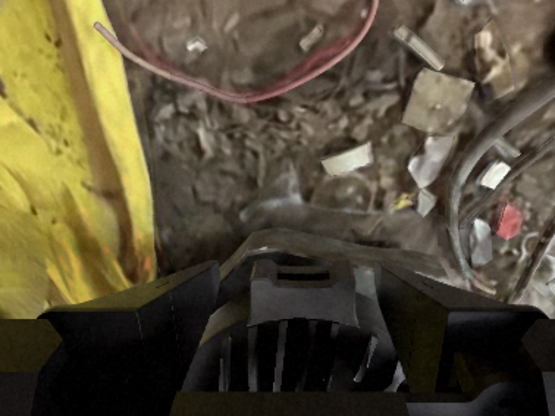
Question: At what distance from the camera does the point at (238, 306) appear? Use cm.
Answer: ~19.8 centimeters

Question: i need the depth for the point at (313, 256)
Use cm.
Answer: ~19.9 centimeters

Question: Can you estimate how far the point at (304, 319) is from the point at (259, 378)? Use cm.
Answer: ~3.7 centimeters

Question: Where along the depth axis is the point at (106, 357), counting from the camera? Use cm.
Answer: ~12.3 centimeters

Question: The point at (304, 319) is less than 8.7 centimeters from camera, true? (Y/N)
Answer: N

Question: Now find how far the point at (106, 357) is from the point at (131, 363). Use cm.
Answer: ~0.7 centimeters

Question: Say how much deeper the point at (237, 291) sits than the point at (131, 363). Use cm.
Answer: ~8.4 centimeters

